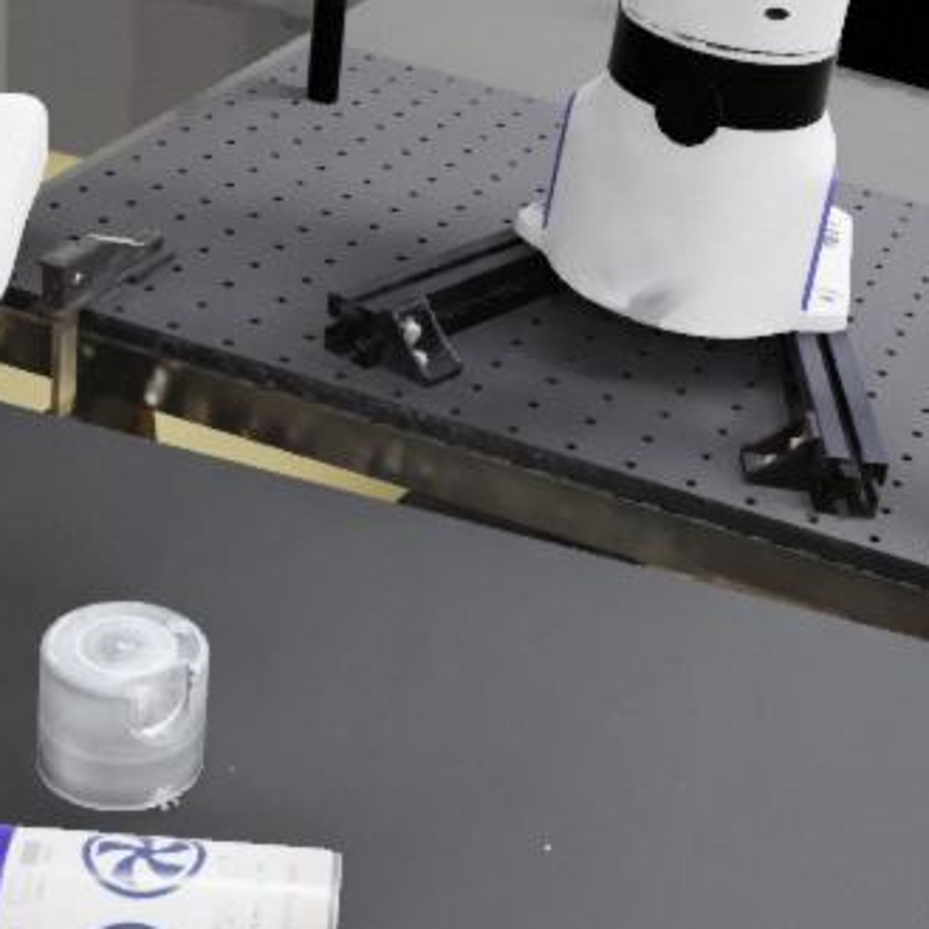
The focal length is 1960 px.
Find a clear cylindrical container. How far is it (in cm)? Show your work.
Pixel: (145, 738)
Endpoints: (118, 810), (126, 601)
Size in the image = √((126 − 118)² + (810 − 601)²) = 209 px
Real size ≈ 7.6 cm
Depth = focal length × real size / size in the image = 1960 × 7.6 / 209 = 71.3 cm
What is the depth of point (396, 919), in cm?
67.1
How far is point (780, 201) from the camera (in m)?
0.972
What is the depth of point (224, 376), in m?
0.961
